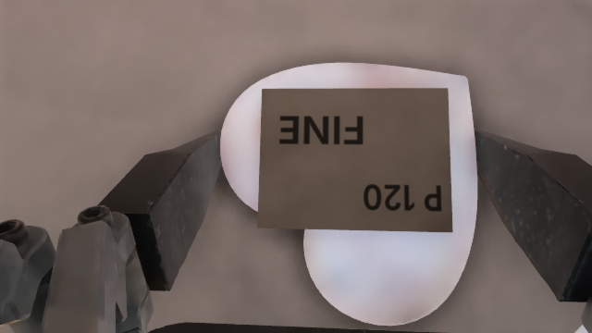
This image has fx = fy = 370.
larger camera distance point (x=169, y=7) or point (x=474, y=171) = point (x=169, y=7)
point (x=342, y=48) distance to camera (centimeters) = 13.9
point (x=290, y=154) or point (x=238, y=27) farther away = point (x=238, y=27)
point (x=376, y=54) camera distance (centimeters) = 13.8
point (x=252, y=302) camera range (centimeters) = 13.0
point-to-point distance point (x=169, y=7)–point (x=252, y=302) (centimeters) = 11.8
